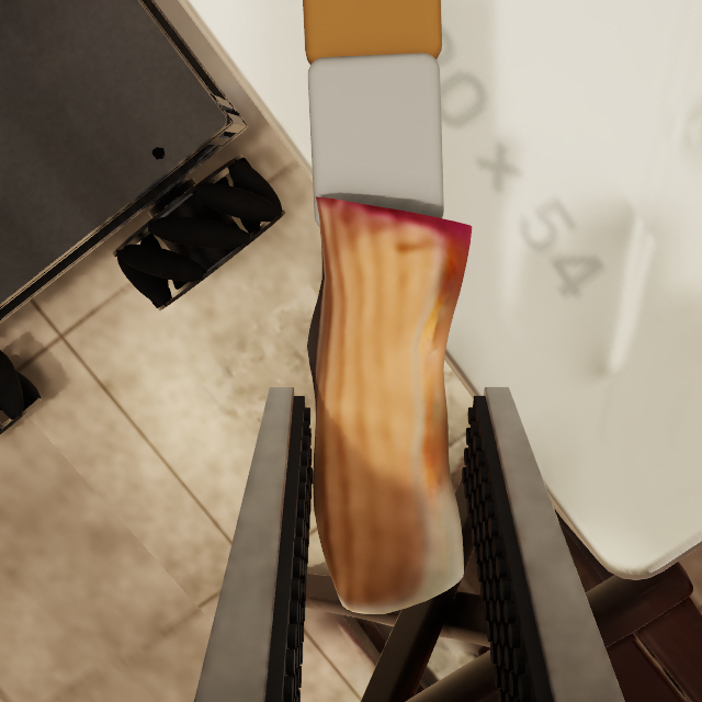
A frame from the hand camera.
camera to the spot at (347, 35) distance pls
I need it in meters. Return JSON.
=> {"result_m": 0.150}
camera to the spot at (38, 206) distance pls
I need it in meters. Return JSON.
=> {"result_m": 0.672}
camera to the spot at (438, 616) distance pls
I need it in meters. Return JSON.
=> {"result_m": 0.775}
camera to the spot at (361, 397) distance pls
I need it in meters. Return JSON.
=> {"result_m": 0.150}
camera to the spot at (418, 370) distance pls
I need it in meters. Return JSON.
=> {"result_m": 0.147}
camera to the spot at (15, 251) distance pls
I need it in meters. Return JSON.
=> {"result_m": 0.680}
